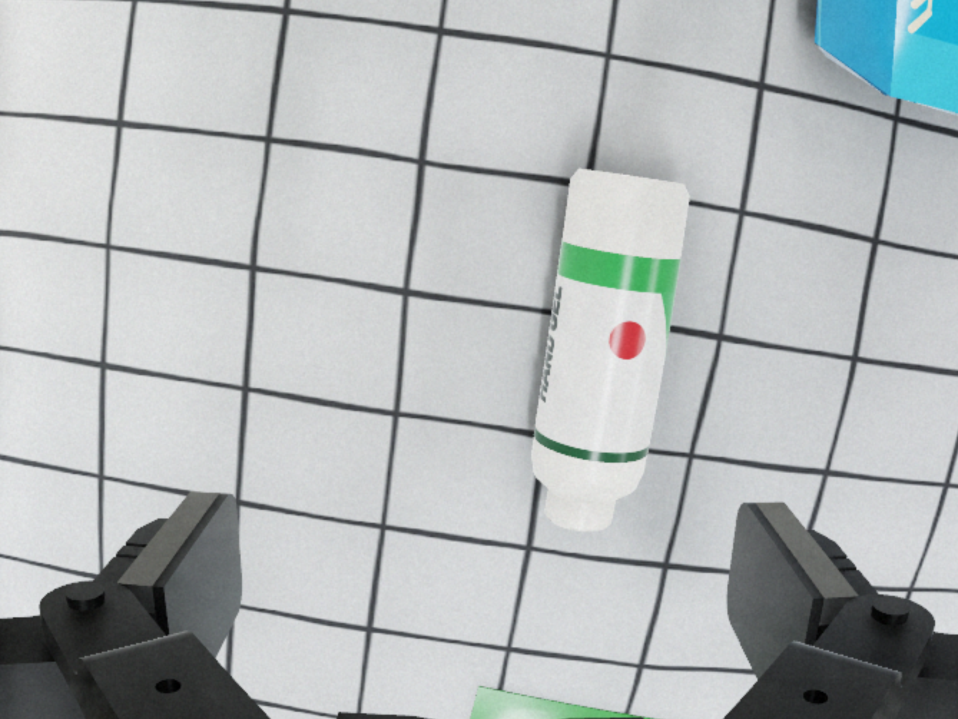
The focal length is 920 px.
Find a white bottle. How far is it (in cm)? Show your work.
Position in the image: (635, 262)
Edges: (584, 505), (631, 176)
Span in pixels = sqrt((631 - 584)^2 + (505 - 176)^2) = 332 px
Real span: about 8.9 cm
Depth = focal length * real span / span in pixels = 920 * 8.9 / 332 = 24.7 cm
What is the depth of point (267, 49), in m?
0.256
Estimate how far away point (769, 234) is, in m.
0.260
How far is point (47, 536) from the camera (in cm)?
29.2
